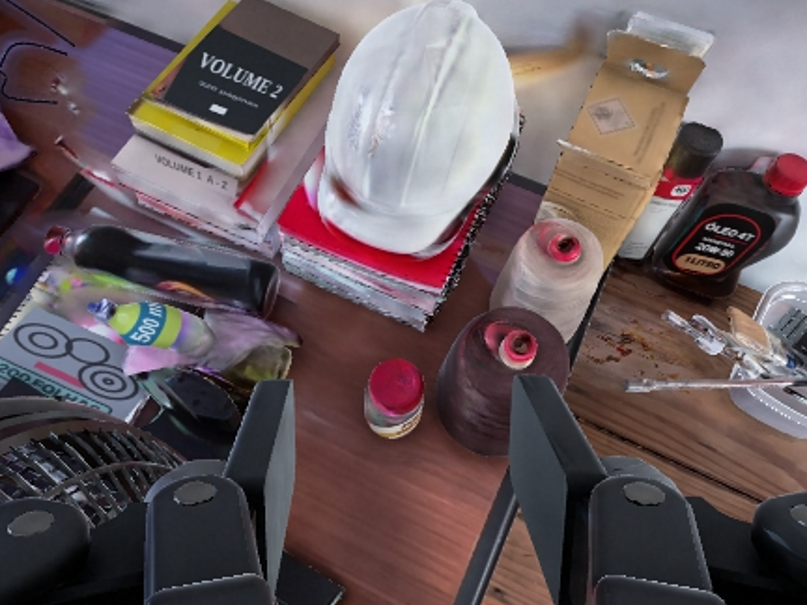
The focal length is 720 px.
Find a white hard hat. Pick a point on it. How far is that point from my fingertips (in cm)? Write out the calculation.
Where the fingertips would meet: at (402, 422), depth ~ 14.0 cm
White hard hat: at (393, 168), depth ~ 70.6 cm
Ahead = object depth - fingertip depth = 70.6 - 14.0 = 56.6 cm
Right of the fingertips ~ 1.7 cm
Down from the fingertips ~ -11.1 cm
Straight-line distance = sqrt(ahead**2 + right**2 + down**2) = sqrt(56.6**2 + 1.7**2 + (-11.1)**2) = 57.7 cm
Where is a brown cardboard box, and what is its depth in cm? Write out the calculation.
Position in the image: (621, 142)
Opposite edges: (570, 132), (662, 169)
Apparent size = sqrt((662 - 570)**2 + (169 - 132)**2) = 99 px
Physical size ~ 10.1 cm
Distance = focal length * physical size / apparent size = 720 * 10.1 / 99 = 73.5 cm
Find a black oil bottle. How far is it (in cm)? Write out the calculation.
Position in the image: (720, 249)
Opposite edges: (685, 206), (761, 261)
Apparent size = sqrt((761 - 685)**2 + (261 - 206)**2) = 94 px
Physical size ~ 11.3 cm
Distance = focal length * physical size / apparent size = 720 * 11.3 / 94 = 86.6 cm
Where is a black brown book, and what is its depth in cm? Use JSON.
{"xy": [219, 94], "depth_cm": 90.0}
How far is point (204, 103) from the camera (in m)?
0.892
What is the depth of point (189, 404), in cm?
77.9
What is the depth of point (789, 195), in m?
0.819
